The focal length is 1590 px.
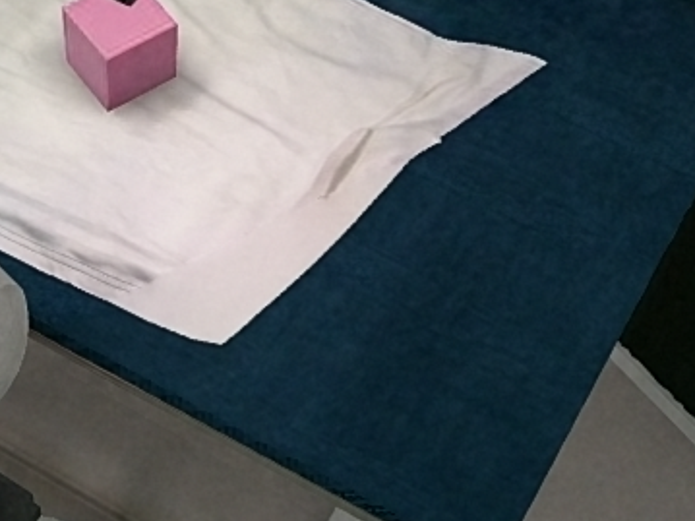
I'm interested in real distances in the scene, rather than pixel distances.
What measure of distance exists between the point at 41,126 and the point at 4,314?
1.768 ft

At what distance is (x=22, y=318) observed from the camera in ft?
2.666

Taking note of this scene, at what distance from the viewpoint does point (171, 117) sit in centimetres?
132.8

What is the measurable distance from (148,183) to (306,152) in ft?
0.444

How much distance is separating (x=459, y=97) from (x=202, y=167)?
0.234 m

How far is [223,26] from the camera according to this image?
1.387 m

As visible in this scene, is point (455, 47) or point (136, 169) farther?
point (455, 47)

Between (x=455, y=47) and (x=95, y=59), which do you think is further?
(x=455, y=47)

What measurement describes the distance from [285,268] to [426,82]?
0.229 metres

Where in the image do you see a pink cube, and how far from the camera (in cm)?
(130, 64), 129.3 cm

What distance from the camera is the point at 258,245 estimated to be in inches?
50.00

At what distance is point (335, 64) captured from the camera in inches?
54.23

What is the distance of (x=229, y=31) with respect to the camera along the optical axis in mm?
1384

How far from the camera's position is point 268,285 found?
4.102ft

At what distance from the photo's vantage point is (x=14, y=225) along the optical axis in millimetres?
1257

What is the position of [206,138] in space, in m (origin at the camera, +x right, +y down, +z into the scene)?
(-0.118, -0.102, 1.320)

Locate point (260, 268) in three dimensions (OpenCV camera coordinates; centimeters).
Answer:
(-6.9, 0.6, 125.8)
